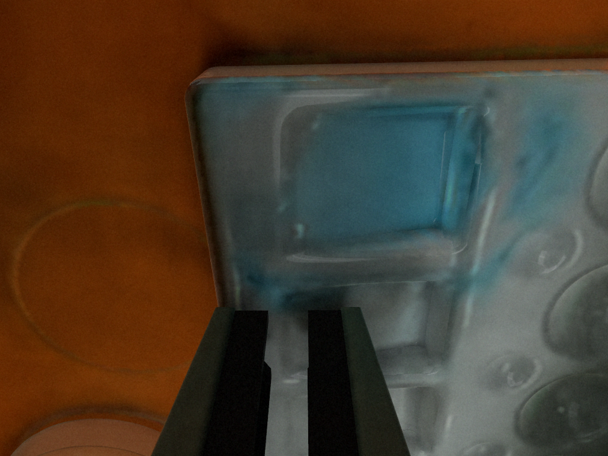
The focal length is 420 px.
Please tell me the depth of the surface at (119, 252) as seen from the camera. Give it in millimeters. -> 121 mm
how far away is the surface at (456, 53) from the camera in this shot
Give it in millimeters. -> 100 mm
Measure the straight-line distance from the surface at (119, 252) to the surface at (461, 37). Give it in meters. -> 0.107 m
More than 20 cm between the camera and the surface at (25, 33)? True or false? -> false
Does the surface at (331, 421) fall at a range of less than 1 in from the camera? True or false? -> false
